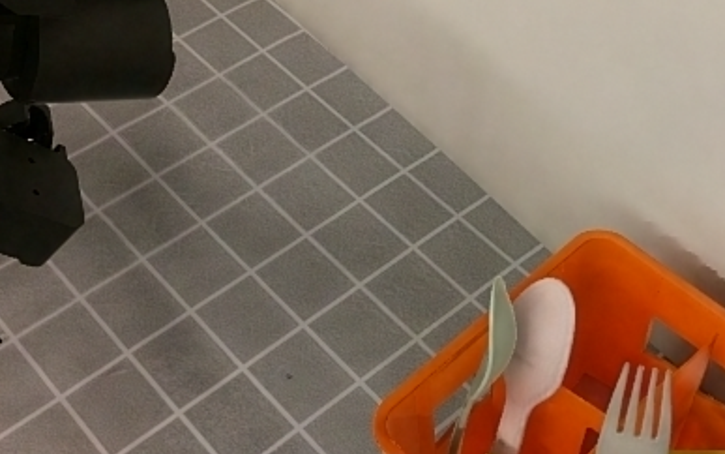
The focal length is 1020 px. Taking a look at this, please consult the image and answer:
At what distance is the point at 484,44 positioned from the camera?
51.7cm

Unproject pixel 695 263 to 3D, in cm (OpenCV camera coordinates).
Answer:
(15.3, 1.6, 45.3)

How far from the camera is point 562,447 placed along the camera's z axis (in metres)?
0.406

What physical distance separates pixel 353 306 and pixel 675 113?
21.5 centimetres

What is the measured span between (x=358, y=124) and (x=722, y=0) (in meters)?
0.311

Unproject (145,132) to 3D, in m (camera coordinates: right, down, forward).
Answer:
(-0.130, -0.057, 0.649)

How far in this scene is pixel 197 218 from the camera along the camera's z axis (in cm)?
60.2

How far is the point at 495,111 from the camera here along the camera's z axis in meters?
0.542

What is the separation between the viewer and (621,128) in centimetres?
45.2

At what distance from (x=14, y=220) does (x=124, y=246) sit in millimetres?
129

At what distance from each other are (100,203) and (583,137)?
0.289 metres

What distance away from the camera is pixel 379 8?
59.7cm

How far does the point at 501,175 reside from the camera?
0.573 meters

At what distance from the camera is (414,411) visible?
385mm
